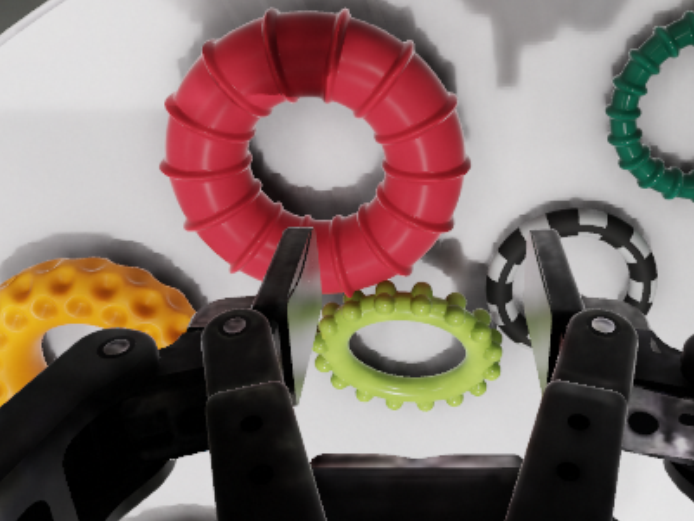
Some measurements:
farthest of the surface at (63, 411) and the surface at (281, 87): the surface at (281, 87)
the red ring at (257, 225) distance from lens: 9 in
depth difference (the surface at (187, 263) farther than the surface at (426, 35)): 2 in
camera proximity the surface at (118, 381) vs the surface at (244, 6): the surface at (118, 381)
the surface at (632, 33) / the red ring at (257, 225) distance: 5 in
